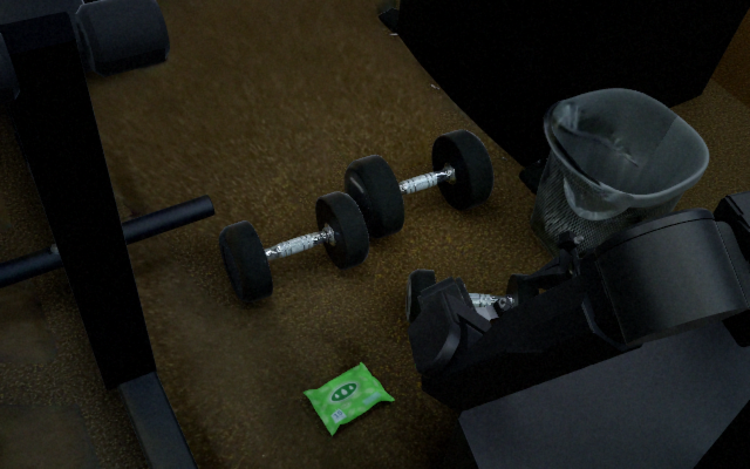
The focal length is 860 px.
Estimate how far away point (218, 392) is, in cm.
154.5
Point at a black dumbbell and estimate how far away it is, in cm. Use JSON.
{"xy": [247, 255], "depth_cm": 157.3}
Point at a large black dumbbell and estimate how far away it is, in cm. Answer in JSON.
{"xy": [369, 187], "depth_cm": 168.9}
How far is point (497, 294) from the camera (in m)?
1.735
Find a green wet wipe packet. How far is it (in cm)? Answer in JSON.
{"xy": [341, 402], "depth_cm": 151.6}
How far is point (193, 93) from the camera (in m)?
2.048
